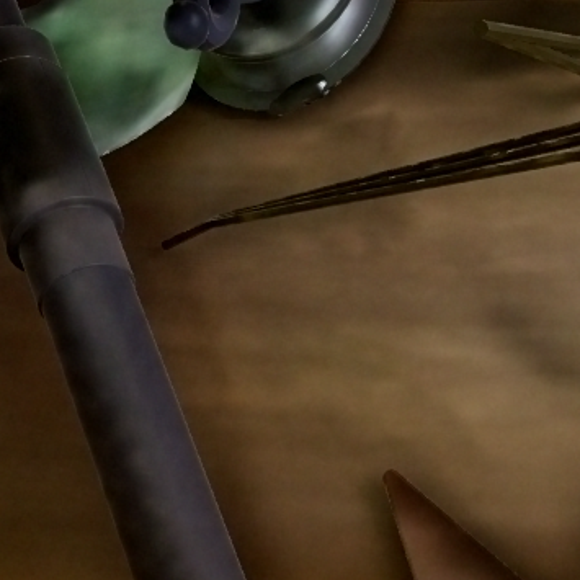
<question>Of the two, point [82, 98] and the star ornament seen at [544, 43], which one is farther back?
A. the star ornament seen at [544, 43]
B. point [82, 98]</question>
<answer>B. point [82, 98]</answer>
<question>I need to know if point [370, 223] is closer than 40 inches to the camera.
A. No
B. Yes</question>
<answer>B. Yes</answer>
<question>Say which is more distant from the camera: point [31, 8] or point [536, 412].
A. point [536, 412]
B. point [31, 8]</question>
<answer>B. point [31, 8]</answer>
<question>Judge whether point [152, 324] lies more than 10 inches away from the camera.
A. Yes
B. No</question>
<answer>A. Yes</answer>
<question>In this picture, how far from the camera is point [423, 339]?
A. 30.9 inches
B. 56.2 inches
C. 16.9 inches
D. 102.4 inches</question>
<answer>C. 16.9 inches</answer>
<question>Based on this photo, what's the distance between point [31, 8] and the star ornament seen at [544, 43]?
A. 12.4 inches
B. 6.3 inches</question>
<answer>A. 12.4 inches</answer>
